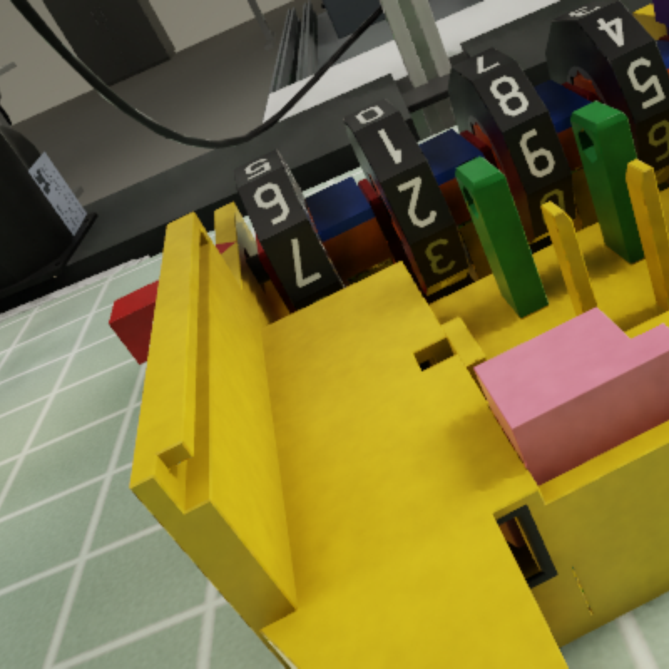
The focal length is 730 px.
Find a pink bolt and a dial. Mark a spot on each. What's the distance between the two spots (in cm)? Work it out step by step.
Pink bolt: at (609, 398), depth ~ 12.6 cm
Dial: at (405, 168), depth ~ 22.2 cm
Offset in the image plane ~ 7.3 cm
Depth offset = 22.2 - 12.6 = 9.6 cm
Distance = sqrt(offset in the image plane**2 + depth offset**2) = sqrt(7.3**2 + 9.6**2) = 12.1 cm
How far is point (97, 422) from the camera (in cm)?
29.4
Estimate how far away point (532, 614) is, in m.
0.105
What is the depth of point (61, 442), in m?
0.291
